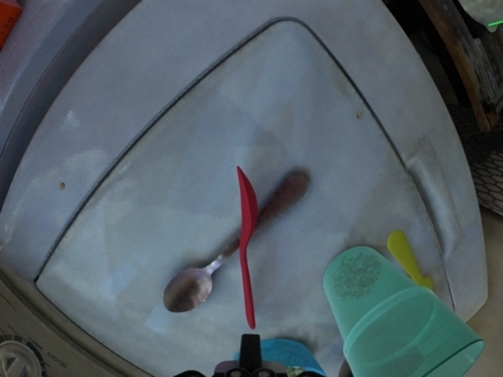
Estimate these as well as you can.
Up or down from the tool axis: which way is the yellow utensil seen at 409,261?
up
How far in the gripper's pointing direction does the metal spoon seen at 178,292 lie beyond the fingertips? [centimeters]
7.5
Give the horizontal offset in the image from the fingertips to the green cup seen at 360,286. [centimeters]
8.2 to the right
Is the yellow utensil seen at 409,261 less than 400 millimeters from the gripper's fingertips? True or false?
true
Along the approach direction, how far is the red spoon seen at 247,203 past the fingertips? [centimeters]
5.2
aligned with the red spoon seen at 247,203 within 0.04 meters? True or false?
false
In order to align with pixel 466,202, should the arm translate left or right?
right
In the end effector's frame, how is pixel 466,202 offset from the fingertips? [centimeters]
26.1 to the right / 8.6 up / 8.2 forward
